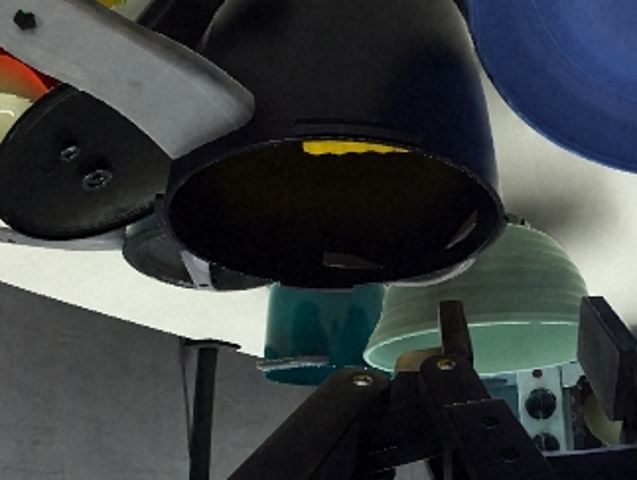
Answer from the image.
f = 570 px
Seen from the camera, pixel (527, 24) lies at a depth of 7.3 inches.
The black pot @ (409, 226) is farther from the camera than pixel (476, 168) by 3.4 inches.
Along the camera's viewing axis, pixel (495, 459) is 3.2 inches out.
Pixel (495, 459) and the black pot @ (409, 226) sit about 6.3 inches from each other.
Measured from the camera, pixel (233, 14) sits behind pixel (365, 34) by 0.9 inches.
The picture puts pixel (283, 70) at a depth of 5.9 inches.
